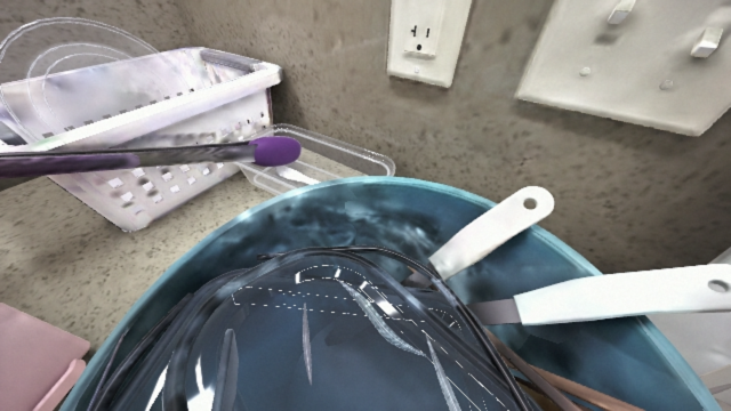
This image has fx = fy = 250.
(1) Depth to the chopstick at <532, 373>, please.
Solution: I'd say 12.2 cm.
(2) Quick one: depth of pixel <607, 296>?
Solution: Around 12.3 cm.
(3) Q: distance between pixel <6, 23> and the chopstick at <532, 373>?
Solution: I'd say 61.8 cm.
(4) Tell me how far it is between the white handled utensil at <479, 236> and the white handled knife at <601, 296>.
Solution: I'd say 6.5 cm.
